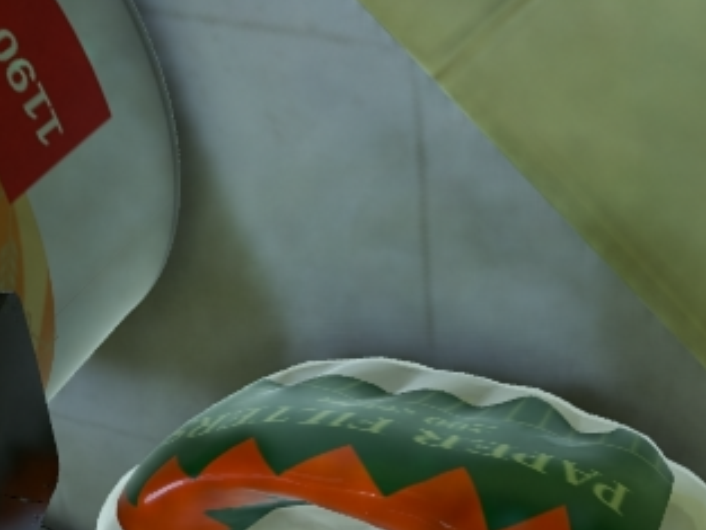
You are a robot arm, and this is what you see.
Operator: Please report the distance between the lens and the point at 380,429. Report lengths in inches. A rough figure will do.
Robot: 8
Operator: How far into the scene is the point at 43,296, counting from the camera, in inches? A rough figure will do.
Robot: 9
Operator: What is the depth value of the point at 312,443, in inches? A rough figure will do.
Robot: 8
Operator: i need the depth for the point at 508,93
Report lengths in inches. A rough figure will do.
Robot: 9
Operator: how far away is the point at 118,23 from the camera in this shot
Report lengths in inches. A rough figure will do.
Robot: 9
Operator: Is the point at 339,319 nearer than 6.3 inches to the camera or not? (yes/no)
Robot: No.
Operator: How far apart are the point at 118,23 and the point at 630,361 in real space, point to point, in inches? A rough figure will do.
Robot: 4
